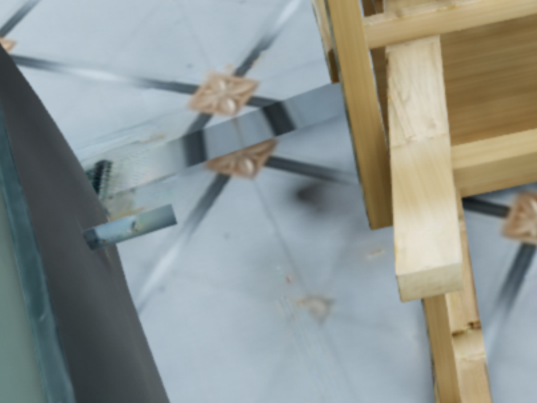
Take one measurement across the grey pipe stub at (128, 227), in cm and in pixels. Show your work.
Real size ≈ 8.7 cm
Endpoints: (86, 241), (174, 213)
Apparent size = sqrt((174 - 86)^2 + (241 - 213)^2) = 92 px
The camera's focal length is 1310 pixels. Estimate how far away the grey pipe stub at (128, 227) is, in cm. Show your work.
Distance from the camera = focal length * real size / apparent size = 1310 * 8.7 / 92 = 123.9 cm
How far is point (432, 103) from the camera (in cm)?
104.2
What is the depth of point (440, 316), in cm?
112.5
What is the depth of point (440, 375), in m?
1.162
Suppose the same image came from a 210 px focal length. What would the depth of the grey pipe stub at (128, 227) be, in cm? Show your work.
Distance from the camera = focal length * real size / apparent size = 210 * 8.7 / 92 = 19.9 cm
